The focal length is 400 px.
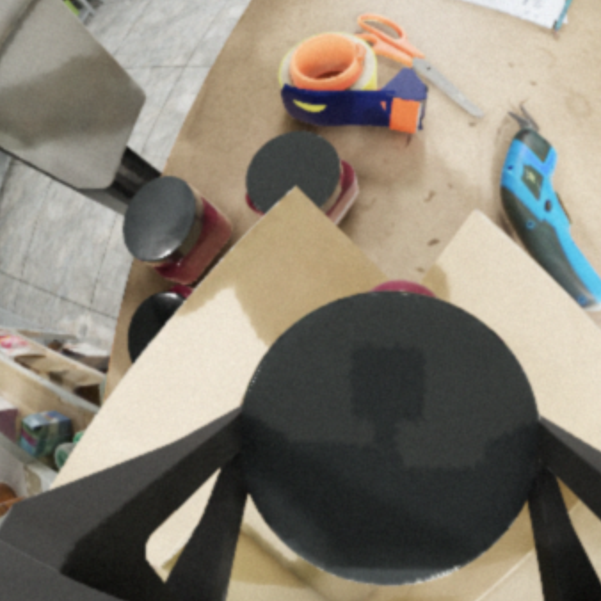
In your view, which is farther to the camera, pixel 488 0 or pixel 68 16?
pixel 488 0

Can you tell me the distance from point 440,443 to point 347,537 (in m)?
0.037

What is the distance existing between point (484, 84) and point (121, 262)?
5.095 feet

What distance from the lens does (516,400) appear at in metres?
0.091

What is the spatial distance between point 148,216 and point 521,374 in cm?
35.5

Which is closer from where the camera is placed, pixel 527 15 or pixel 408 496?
pixel 408 496

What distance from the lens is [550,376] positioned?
172 mm

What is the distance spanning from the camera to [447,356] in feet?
0.321

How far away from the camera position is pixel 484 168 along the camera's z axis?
362 millimetres

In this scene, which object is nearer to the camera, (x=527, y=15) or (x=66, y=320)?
(x=527, y=15)

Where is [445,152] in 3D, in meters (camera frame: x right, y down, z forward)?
(0.144, -0.157, 0.373)

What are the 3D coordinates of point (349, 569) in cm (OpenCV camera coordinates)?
(1.0, 7.4, 9.2)

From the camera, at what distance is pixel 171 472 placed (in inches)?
2.78

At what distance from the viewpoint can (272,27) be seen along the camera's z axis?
1.471 feet

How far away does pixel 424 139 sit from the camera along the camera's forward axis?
38.0cm

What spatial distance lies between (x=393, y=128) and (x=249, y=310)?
0.282 meters

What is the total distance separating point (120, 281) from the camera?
1.576m
